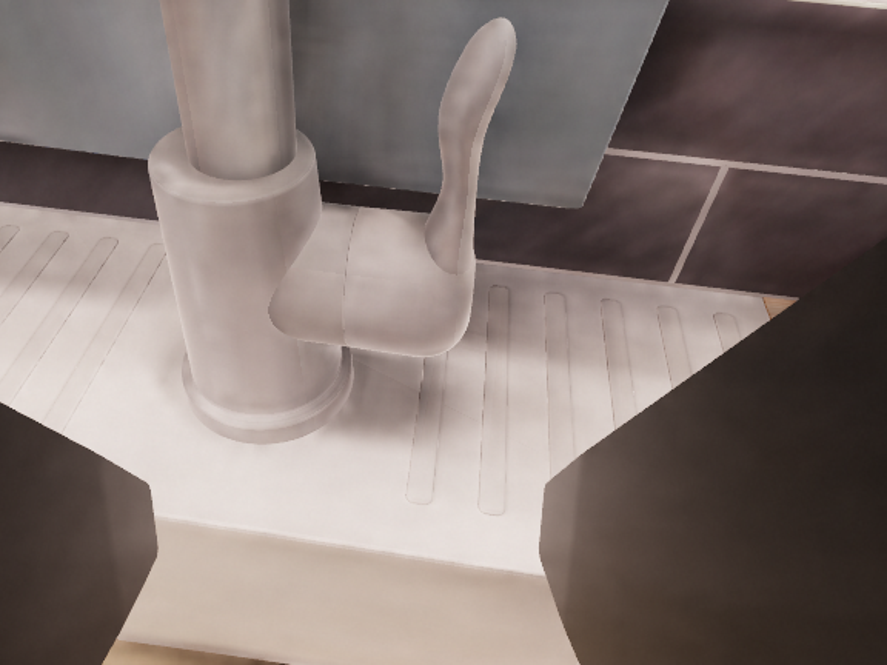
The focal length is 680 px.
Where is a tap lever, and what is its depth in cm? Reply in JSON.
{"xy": [422, 271], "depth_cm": 15.1}
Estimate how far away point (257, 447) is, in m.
0.184
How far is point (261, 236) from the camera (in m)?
0.144
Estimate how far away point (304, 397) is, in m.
0.182
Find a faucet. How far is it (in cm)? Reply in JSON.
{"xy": [224, 37], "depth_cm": 12.2}
